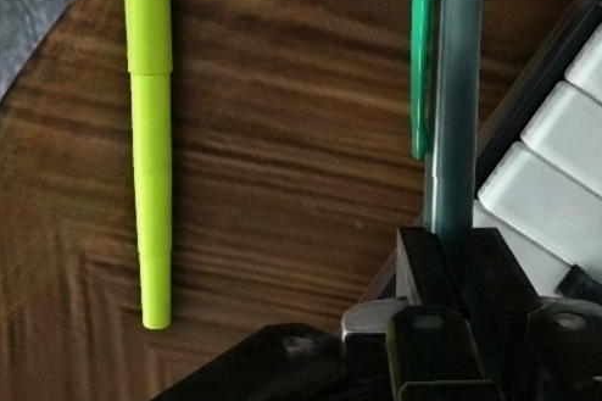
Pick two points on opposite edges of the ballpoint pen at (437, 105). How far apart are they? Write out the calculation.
True size: about 1.2 cm
Edges: (412, 104), (477, 107)
Size in the image = sqrt((477 - 412)^2 + (107 - 104)^2) = 65 px
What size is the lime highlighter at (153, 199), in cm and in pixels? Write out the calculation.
True size: about 7.7 cm
Edges: (150, 74), (158, 328)
Size in the image = sqrt((158 - 150)^2 + (328 - 74)^2) = 254 px
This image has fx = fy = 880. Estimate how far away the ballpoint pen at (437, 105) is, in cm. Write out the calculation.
Distance = focal length * true size / size in the image = 880 * 1.2 / 65 = 16.2 cm
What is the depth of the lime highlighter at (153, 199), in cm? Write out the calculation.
Distance = focal length * true size / size in the image = 880 * 7.7 / 254 = 26.7 cm
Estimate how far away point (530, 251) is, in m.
0.227
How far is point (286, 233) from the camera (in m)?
0.269
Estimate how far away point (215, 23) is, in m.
0.252
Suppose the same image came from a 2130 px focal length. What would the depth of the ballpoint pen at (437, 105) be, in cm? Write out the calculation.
Distance = focal length * true size / size in the image = 2130 * 1.2 / 65 = 39.3 cm
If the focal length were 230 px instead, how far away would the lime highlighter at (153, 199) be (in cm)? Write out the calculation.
Distance = focal length * true size / size in the image = 230 * 7.7 / 254 = 7.0 cm
